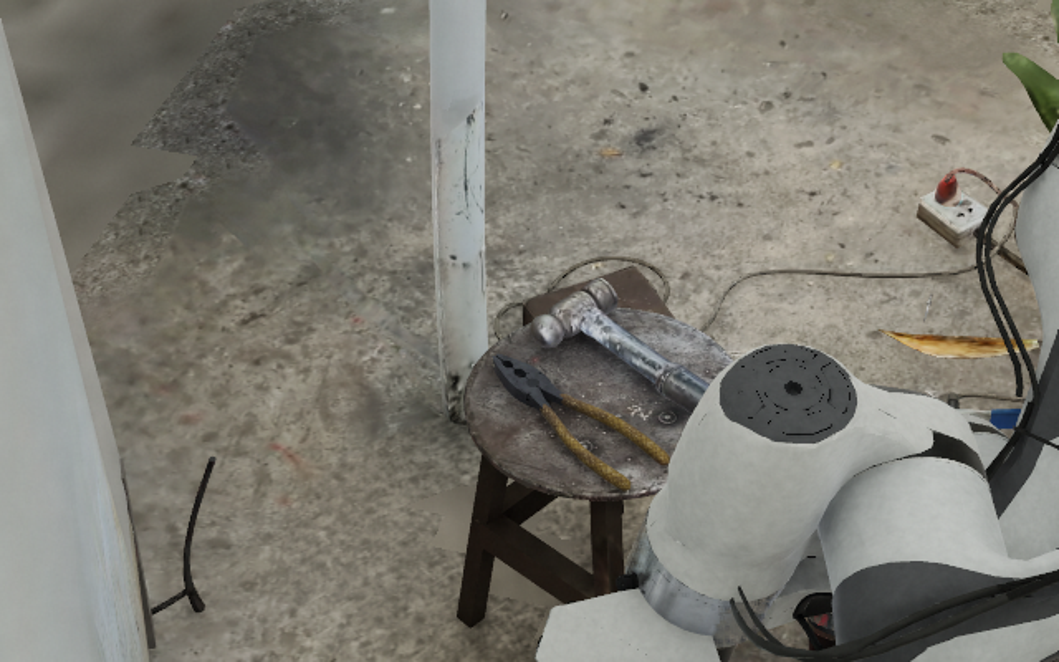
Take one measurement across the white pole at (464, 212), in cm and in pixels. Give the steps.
True size ≈ 4.9 cm
Endpoints: (432, 212), (484, 212)
Apparent size = 484 − 432 = 52 px
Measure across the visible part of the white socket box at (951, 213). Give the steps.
True size ≈ 5.3 cm
Endpoints: (934, 231), (969, 196)
Apparent size = √((969 − 934)² + (231 − 196)²) = 49 px
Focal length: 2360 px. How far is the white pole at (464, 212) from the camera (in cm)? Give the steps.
Distance = focal length × true size / apparent size = 2360 × 4.9 / 52 = 222.4 cm
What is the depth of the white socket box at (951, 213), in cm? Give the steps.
Distance = focal length × true size / apparent size = 2360 × 5.3 / 49 = 255.3 cm
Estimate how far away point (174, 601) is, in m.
2.162
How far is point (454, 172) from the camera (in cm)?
213.7
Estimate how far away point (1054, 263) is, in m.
1.745
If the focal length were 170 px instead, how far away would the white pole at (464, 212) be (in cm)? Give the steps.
Distance = focal length × true size / apparent size = 170 × 4.9 / 52 = 16.0 cm
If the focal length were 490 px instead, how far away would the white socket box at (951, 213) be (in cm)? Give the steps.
Distance = focal length × true size / apparent size = 490 × 5.3 / 49 = 53.0 cm
